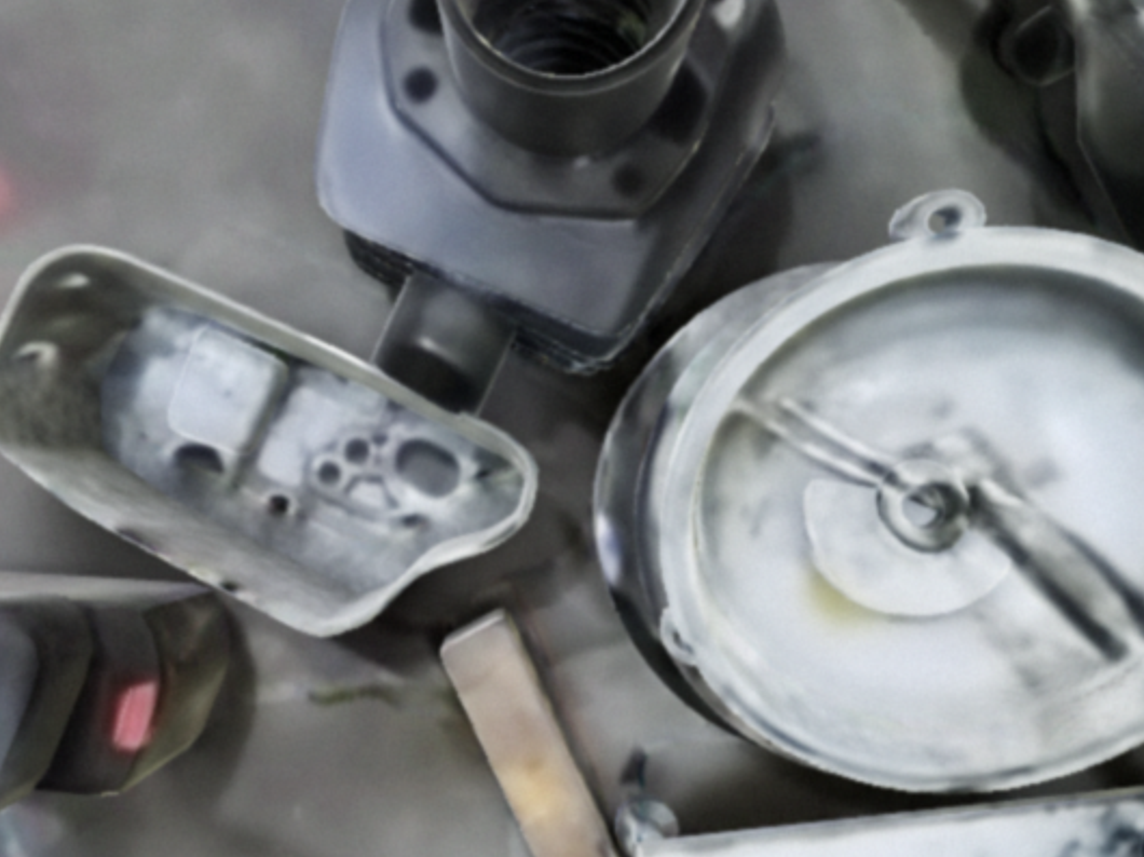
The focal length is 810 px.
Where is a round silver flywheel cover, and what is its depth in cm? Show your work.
Position in the image: (870, 385)
Edge pixels: (993, 789), (1009, 227)
Size in the image = √((1009 − 993)² + (789 − 227)²) = 562 px
Real size ≈ 14.6 cm
Distance from the camera = focal length × real size ÷ size in the image = 810 × 14.6 ÷ 562 = 21.0 cm
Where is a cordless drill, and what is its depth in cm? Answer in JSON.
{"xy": [100, 665], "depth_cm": 28.2}
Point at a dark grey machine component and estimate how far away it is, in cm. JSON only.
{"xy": [560, 169], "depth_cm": 24.2}
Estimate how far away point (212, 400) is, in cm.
32.0
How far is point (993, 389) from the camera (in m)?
0.22
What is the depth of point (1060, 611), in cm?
23.2
